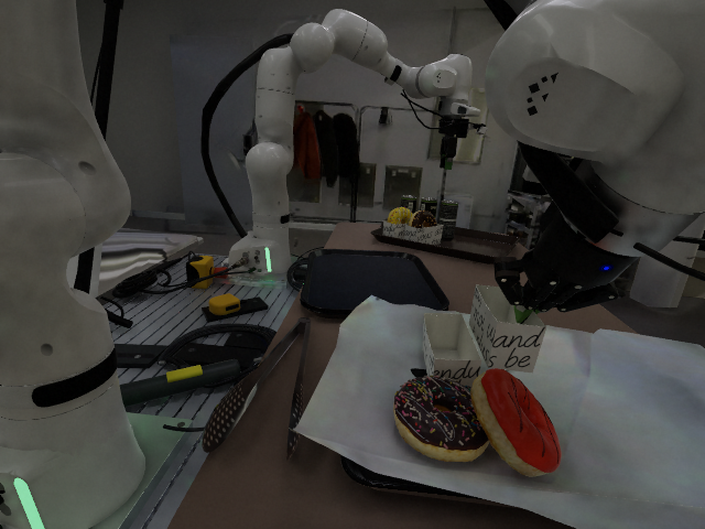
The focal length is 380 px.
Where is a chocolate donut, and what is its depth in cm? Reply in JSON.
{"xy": [438, 421], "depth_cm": 34.3}
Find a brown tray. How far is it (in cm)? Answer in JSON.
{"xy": [492, 245], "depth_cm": 116.1}
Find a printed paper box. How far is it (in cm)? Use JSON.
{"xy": [500, 338], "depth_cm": 40.4}
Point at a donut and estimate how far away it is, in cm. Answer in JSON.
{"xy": [523, 418], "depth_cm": 32.2}
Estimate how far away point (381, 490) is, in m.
0.33
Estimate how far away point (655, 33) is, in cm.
20.3
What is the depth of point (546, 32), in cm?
22.1
